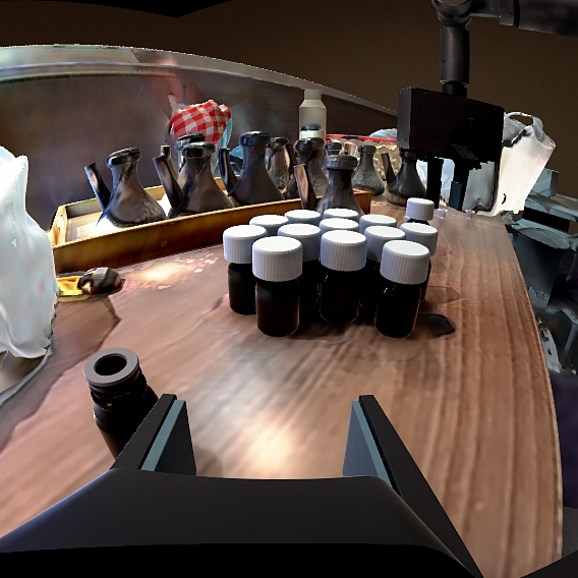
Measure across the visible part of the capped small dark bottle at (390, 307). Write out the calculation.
Physical span: about 2.4 cm
Endpoints: (376, 305), (417, 313)
Apparent span = sqrt((417 - 376)^2 + (313 - 305)^2) = 42 px
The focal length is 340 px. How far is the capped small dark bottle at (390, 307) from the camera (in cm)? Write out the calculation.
Depth = focal length * physical span / apparent span = 340 * 2.4 / 42 = 19.4 cm
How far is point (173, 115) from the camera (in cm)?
56.4
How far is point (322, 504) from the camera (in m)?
0.018
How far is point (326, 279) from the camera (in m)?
0.199
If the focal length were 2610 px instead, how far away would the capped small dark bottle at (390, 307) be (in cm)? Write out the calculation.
Depth = focal length * physical span / apparent span = 2610 * 2.4 / 42 = 149.1 cm
